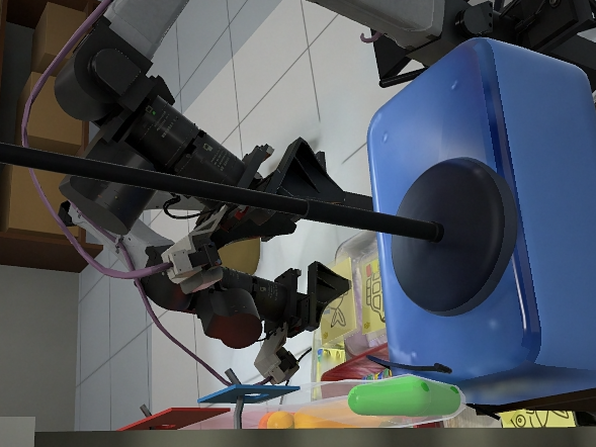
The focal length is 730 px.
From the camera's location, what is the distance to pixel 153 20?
670 mm

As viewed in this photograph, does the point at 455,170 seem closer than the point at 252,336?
Yes

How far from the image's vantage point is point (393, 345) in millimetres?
567

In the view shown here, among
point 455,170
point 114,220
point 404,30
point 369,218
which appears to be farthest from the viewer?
point 404,30

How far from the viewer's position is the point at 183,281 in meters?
0.671

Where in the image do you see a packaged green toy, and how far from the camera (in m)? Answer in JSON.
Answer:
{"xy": [354, 410], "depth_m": 0.441}

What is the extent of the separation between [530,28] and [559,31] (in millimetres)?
43

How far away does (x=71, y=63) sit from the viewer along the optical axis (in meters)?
0.626

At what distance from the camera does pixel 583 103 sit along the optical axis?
0.555m

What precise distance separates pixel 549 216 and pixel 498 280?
2.32 inches

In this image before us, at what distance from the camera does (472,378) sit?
492 millimetres

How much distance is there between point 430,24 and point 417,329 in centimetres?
44.6

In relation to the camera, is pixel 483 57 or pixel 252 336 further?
pixel 252 336

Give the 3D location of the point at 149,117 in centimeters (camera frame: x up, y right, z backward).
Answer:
(9.5, -13.4, -65.4)

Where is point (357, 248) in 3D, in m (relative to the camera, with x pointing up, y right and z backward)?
(-0.040, 0.095, -1.160)

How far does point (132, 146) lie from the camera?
2.188ft

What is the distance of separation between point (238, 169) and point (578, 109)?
304 millimetres

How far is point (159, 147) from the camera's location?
2.170 ft
